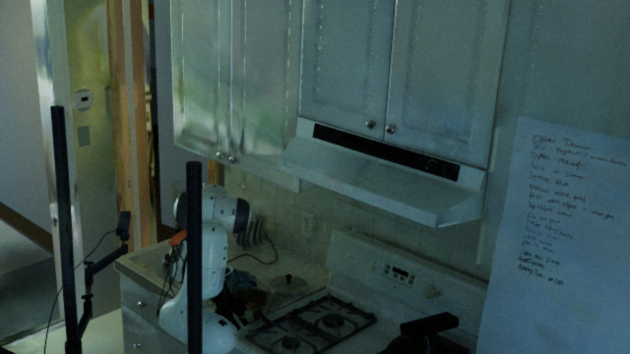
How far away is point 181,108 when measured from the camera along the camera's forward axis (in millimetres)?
2954

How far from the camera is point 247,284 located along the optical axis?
2.827 meters

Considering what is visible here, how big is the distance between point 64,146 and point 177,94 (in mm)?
1163

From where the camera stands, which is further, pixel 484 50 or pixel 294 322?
pixel 294 322

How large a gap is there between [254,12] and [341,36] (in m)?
0.428

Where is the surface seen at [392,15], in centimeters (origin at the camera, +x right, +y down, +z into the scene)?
(23.3, -48.8, 209.8)

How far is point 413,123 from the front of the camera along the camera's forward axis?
7.000 feet

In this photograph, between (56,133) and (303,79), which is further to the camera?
(303,79)

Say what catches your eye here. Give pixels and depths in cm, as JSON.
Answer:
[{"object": "lid", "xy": [284, 289], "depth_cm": 277.7}, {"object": "cabinet door", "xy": [212, 112], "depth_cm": 281.4}, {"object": "burner grate", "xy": [304, 324], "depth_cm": 258.5}]

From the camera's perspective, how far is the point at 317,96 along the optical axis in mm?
2382

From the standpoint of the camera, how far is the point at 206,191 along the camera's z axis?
6.756ft

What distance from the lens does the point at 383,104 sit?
2195 millimetres

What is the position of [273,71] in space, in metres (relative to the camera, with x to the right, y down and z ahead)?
(-0.151, -0.383, 2.517)

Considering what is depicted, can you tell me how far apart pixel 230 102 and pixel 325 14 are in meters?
0.630

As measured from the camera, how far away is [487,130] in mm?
1963

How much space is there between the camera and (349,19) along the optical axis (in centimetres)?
220.6

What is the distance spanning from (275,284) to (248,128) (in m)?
0.643
